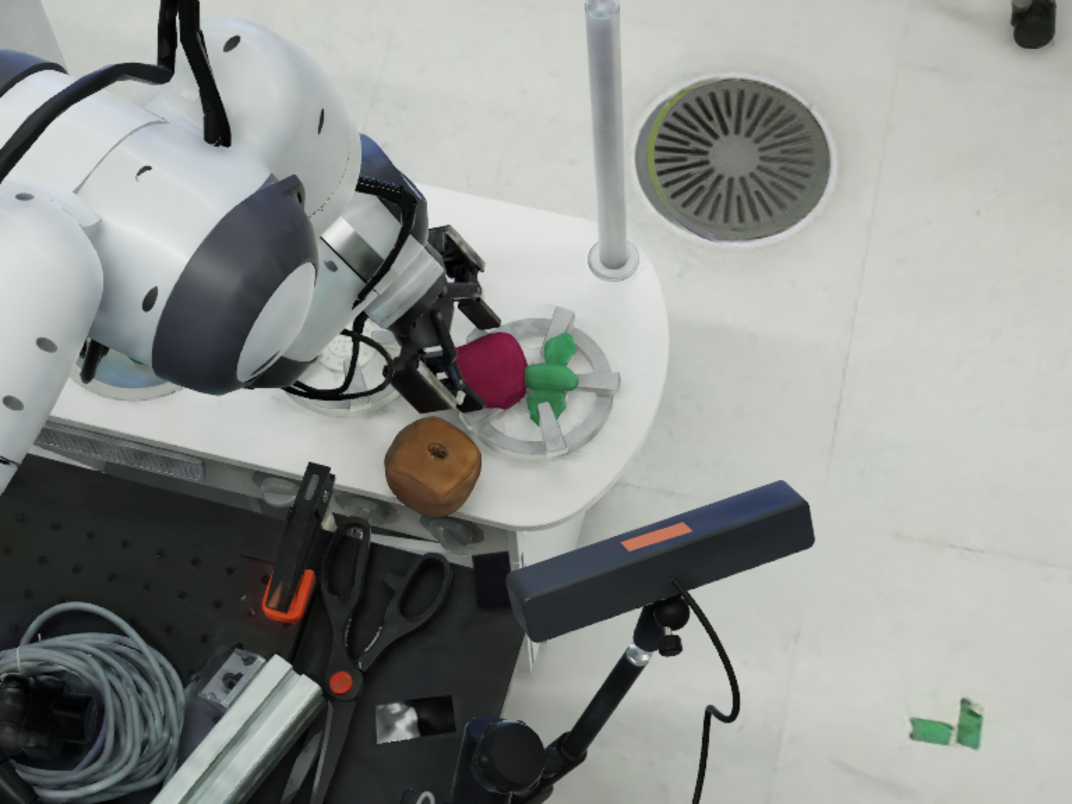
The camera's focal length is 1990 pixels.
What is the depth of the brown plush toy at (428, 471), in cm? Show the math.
True size: about 7.7 cm
Edges: (408, 506), (456, 426)
Size in the image = sqrt((456 - 408)^2 + (506 - 426)^2) = 93 px
Depth = focal length * true size / size in the image = 1990 * 7.7 / 93 = 164.8 cm
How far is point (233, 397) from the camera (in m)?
1.699
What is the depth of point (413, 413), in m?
1.686
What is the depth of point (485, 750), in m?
1.085
